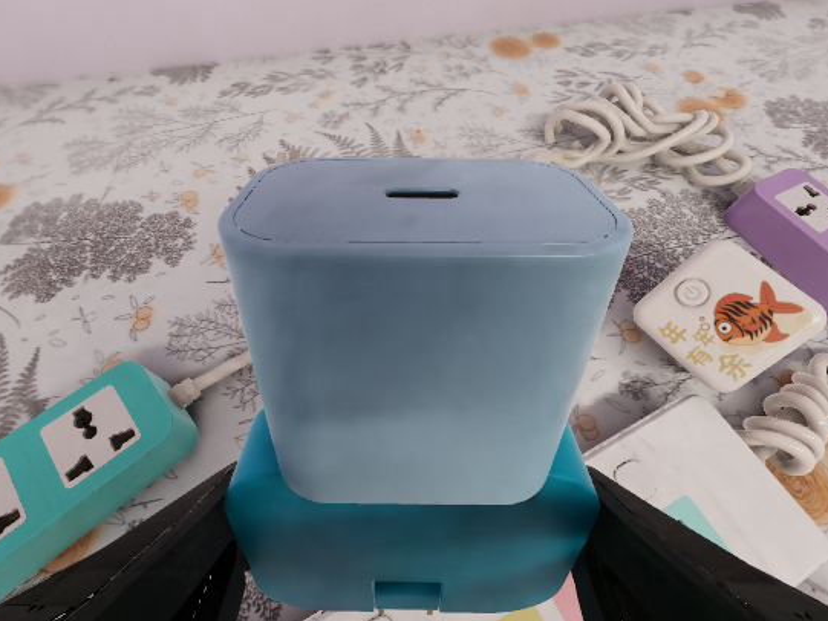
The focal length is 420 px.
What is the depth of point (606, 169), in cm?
33.2
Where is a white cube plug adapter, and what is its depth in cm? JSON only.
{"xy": [733, 292], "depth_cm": 19.6}
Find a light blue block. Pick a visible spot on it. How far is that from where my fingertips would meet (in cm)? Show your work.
Where the fingertips would meet: at (409, 487), depth ≈ 9.0 cm
Light blue block: at (334, 273), depth ≈ 3.8 cm
Ahead = object depth - fingertip depth = 3.8 - 9.0 = -5.2 cm
Right of the fingertips ≈ -0.8 cm
Down from the fingertips ≈ -4.3 cm
Straight-line distance = sqrt(ahead^2 + right^2 + down^2) = sqrt((-5.2)^2 + (-0.8)^2 + (-4.3)^2) = 6.8 cm
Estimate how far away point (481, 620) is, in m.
0.161
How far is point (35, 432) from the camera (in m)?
0.192
